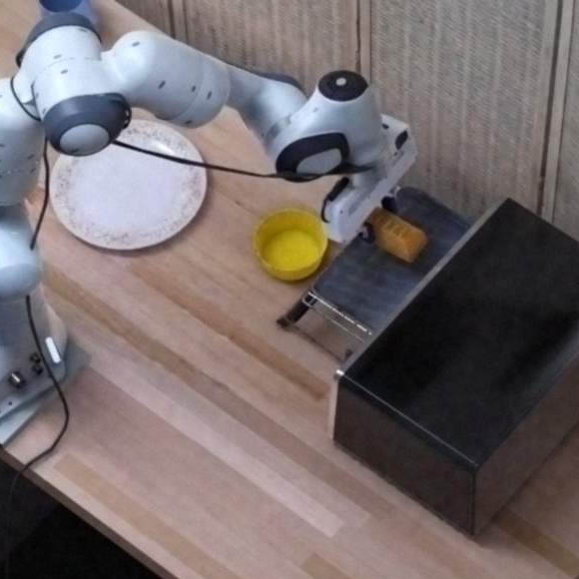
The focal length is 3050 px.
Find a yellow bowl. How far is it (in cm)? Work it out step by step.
Position in the image: (299, 253)
Opposite edges: (276, 212), (307, 275)
Size in the image = √((307 − 276)² + (275 − 212)²) = 70 px
True size ≈ 11.6 cm
Distance from the camera = focal length × true size / size in the image = 3050 × 11.6 / 70 = 505.4 cm
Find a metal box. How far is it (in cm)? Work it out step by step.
Position in the image: (530, 357)
Opposite edges: (352, 453), (555, 226)
Size in the image = √((555 − 352)² + (453 − 226)²) = 305 px
True size ≈ 45.8 cm
Distance from the camera = focal length × true size / size in the image = 3050 × 45.8 / 305 = 458.0 cm
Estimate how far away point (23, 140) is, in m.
4.252
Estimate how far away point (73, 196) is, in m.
4.920
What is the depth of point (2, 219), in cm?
442.2
